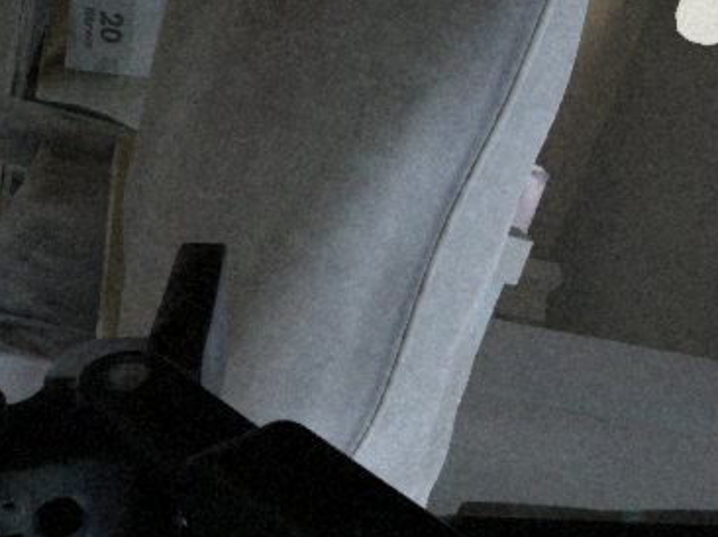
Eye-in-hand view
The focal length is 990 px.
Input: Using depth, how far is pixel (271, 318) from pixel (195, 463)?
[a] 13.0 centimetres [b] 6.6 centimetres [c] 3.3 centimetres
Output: a
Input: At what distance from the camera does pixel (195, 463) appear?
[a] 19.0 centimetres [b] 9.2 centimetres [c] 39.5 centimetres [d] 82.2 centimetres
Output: b
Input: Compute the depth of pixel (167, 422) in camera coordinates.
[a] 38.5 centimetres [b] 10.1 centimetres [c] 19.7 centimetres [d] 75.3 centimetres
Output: b
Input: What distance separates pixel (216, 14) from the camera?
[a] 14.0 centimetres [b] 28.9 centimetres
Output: b
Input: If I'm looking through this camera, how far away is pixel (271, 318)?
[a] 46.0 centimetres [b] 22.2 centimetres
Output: b
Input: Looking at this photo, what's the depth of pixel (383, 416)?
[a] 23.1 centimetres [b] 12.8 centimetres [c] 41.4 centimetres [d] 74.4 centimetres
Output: a
